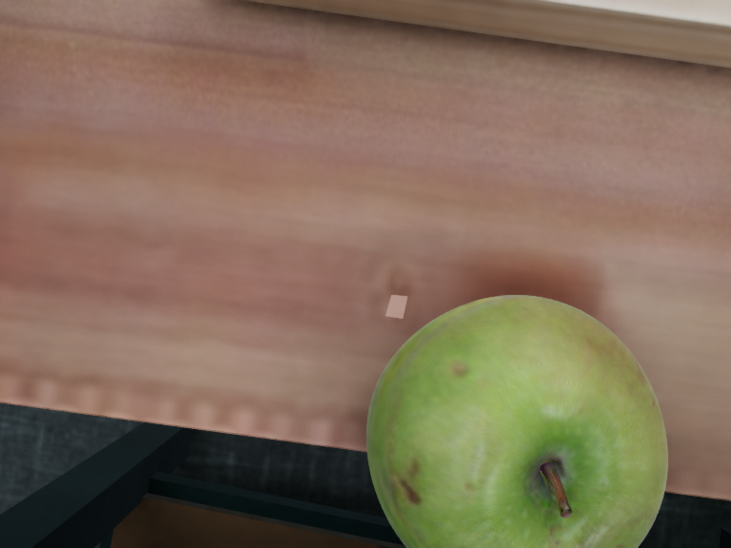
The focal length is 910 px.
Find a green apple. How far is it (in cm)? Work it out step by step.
Position in the image: (510, 371)
Edge pixels: (367, 421), (663, 421)
Size in pixels = 663 - 367 = 296 px
Physical size ≈ 6.5 cm
Depth = focal length × physical size / size in pixels = 910 × 6.5 / 296 = 20.0 cm
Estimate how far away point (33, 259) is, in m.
0.254
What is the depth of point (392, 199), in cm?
25.3
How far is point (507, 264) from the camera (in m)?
0.252
